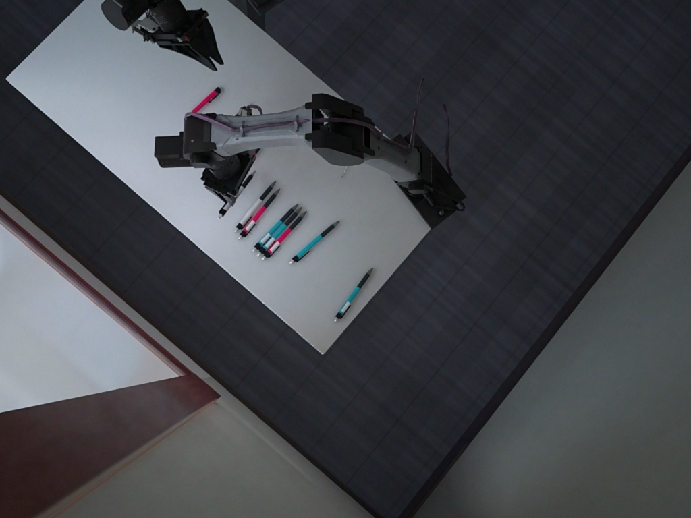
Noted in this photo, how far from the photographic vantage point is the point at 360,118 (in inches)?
47.91

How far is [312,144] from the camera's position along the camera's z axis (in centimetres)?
115.0

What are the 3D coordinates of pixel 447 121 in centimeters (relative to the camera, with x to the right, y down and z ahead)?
(22.2, -30.0, 157.3)

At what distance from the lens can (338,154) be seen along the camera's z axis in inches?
46.53

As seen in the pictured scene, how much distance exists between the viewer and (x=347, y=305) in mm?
1515

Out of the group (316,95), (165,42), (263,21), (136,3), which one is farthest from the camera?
(263,21)

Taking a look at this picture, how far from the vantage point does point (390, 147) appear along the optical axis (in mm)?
1308

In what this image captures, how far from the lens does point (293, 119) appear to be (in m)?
1.167

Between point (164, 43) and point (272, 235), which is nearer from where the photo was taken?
point (164, 43)

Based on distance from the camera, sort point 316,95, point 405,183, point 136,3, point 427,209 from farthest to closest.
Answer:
1. point 427,209
2. point 405,183
3. point 136,3
4. point 316,95

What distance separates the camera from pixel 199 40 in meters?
1.355

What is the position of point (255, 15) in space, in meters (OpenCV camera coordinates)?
(-0.225, -0.607, 1.798)

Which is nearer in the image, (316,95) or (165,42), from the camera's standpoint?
(316,95)

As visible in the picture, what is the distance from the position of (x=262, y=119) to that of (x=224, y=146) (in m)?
0.080

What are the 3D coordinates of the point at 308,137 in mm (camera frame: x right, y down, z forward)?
(-60, -194, 1154)

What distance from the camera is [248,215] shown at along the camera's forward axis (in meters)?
1.519

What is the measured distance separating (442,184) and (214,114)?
566 mm

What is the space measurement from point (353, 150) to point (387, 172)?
0.193 metres

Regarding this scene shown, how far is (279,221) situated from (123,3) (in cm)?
52.8

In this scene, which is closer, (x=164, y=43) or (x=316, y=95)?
(x=316, y=95)

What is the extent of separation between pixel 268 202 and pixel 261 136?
13.98 inches

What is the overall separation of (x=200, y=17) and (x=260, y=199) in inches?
15.33

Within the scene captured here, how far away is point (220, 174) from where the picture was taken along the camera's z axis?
1.356m
